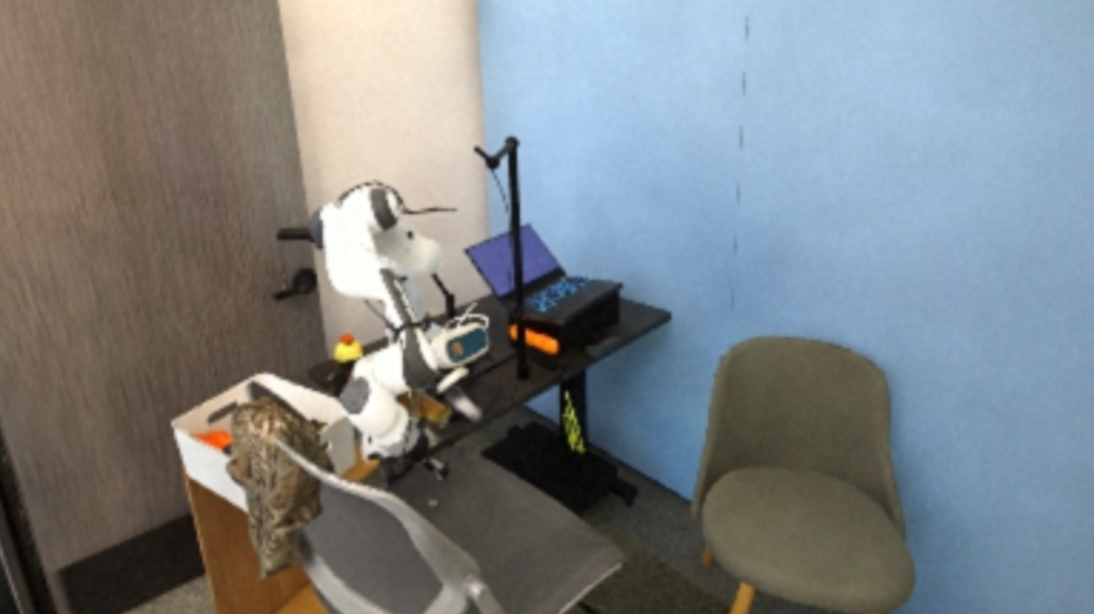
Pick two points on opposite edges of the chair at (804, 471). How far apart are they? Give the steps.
True size: about 68.2 cm
Edges: (804, 337), (804, 605)
Apparent size = 605 - 337 = 268 px
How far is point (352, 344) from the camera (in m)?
1.996
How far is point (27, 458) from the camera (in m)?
1.820
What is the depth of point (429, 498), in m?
1.414
